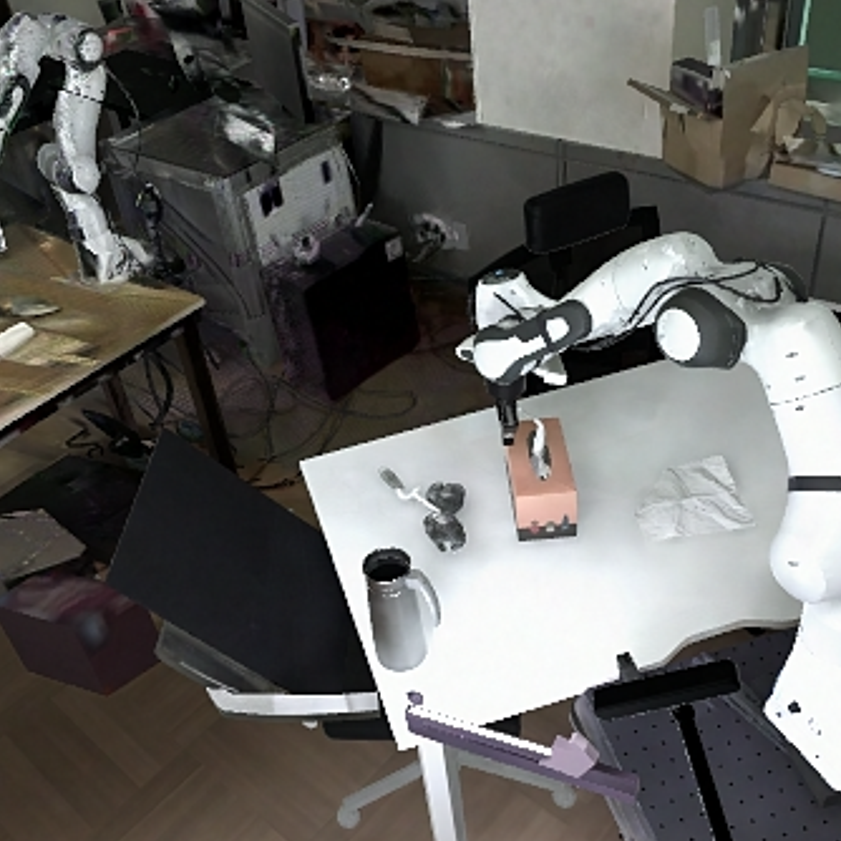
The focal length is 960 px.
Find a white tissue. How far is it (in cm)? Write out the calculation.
Location: (706, 489)
Endpoints: (634, 511), (737, 490)
Span in pixels = √((737 - 634)² + (511 - 490)²) = 105 px
True span ≈ 21.0 cm
Depth = focal length × true span / span in pixels = 960 × 21.0 / 105 = 192.0 cm
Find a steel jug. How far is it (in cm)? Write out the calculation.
Location: (394, 630)
Endpoints: (370, 612), (437, 603)
Span in pixels = √((437 - 370)² + (612 - 603)²) = 68 px
True span ≈ 11.7 cm
Depth = focal length × true span / span in pixels = 960 × 11.7 / 68 = 165.2 cm
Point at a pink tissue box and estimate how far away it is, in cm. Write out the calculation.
Location: (555, 494)
Endpoints: (508, 484), (571, 475)
Span in pixels = √((571 - 508)² + (484 - 475)²) = 64 px
True span ≈ 12.9 cm
Depth = focal length × true span / span in pixels = 960 × 12.9 / 64 = 193.5 cm
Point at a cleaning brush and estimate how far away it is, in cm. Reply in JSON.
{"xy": [439, 522], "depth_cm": 192.9}
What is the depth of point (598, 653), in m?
1.69
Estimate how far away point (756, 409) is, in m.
2.13
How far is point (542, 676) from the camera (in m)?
1.68
